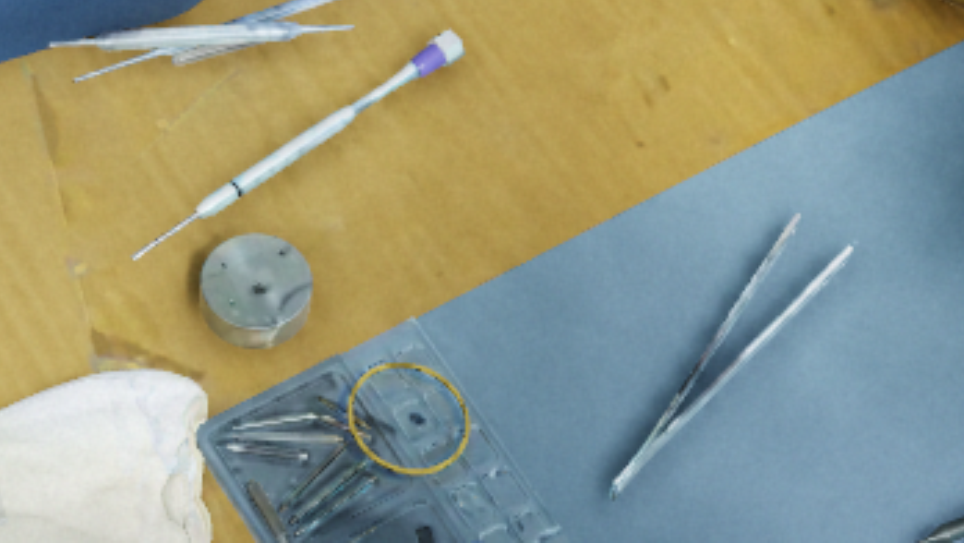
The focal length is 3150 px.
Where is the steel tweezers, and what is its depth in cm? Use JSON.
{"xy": [782, 319], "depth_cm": 82.2}
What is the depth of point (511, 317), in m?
0.83
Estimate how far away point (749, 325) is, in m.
0.83
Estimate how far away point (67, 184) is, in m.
0.84
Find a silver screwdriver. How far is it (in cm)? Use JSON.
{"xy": [214, 203], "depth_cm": 83.8}
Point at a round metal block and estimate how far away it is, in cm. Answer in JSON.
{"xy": [250, 314], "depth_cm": 81.3}
